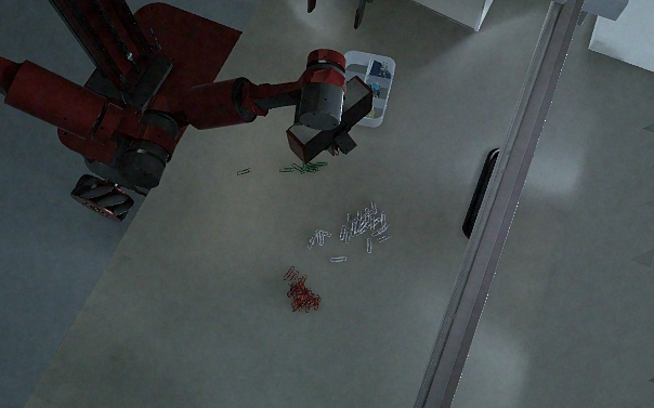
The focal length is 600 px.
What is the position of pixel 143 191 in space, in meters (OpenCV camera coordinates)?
(-0.547, -0.039, 1.787)

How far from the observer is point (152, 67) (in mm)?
1730

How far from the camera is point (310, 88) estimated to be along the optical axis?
827 mm

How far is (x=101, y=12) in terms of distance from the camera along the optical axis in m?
1.427

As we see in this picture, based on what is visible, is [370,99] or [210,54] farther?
[210,54]

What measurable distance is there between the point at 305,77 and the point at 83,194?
1.177 meters

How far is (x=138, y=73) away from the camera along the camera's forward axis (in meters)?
1.683

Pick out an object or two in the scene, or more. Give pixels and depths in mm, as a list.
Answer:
- pinkish divider (467, 328): 749 mm

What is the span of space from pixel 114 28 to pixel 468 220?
3.283ft

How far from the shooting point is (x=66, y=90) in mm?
888

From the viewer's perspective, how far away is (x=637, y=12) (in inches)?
47.82

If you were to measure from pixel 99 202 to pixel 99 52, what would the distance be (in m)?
0.487

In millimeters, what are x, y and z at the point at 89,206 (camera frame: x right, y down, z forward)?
(-737, 6, 1866)

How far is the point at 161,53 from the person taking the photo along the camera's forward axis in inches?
69.42

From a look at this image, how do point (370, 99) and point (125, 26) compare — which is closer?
point (370, 99)

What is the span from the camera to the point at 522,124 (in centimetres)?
102.2

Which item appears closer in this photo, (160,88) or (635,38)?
(635,38)

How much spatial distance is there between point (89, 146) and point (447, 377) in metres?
1.279
